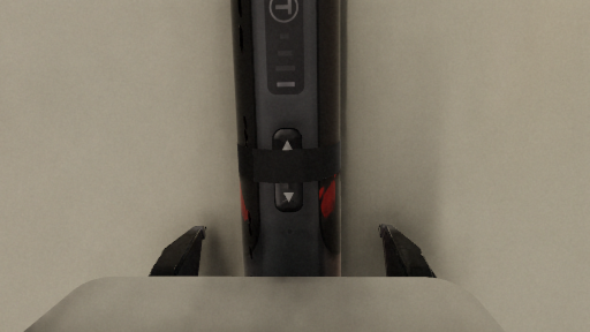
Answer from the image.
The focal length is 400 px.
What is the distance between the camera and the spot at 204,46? about 0.141 m
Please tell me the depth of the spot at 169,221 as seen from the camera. about 0.155 m
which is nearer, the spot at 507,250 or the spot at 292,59 the spot at 292,59
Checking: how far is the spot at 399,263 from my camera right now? about 0.118 m
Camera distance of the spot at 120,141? about 0.149 m
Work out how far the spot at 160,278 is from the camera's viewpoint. about 0.036 m
